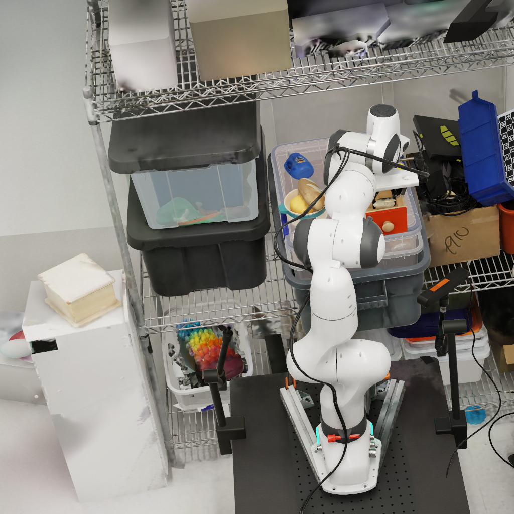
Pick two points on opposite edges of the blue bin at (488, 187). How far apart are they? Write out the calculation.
Physical size ≈ 34.3 cm
Opposite edges: (471, 99), (493, 204)
Apparent size = sqrt((493 - 471)^2 + (204 - 99)^2) = 107 px
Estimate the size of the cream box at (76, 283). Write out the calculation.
Physical size ≈ 19.9 cm
Opposite edges: (65, 261), (94, 319)
Apparent size = sqrt((94 - 65)^2 + (319 - 261)^2) = 65 px
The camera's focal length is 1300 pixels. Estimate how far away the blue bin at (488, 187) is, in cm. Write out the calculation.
Depth = focal length * physical size / apparent size = 1300 * 34.3 / 107 = 416.7 cm
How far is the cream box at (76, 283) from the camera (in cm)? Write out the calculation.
Depth = focal length * physical size / apparent size = 1300 * 19.9 / 65 = 398.0 cm
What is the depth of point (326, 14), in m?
3.539
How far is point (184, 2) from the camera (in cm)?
372.8
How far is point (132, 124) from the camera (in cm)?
376.7
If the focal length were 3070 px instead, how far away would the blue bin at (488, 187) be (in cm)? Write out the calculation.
Depth = focal length * physical size / apparent size = 3070 * 34.3 / 107 = 984.1 cm
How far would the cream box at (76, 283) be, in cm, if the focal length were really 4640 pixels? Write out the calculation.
Depth = focal length * physical size / apparent size = 4640 * 19.9 / 65 = 1420.6 cm
